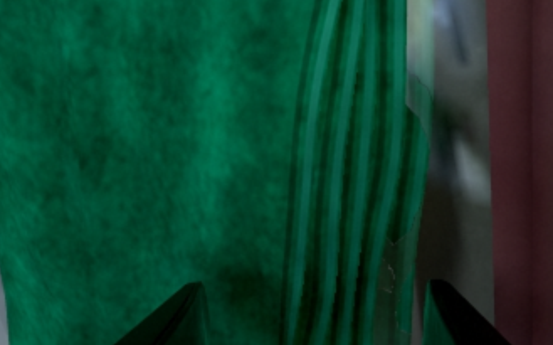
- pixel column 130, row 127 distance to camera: 0.11 metres.
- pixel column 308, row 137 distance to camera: 0.09 metres.
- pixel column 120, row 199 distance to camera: 0.11 metres.
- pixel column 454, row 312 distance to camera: 0.08 metres.
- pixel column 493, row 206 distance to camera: 0.09 metres.
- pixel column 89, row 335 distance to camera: 0.13 metres.
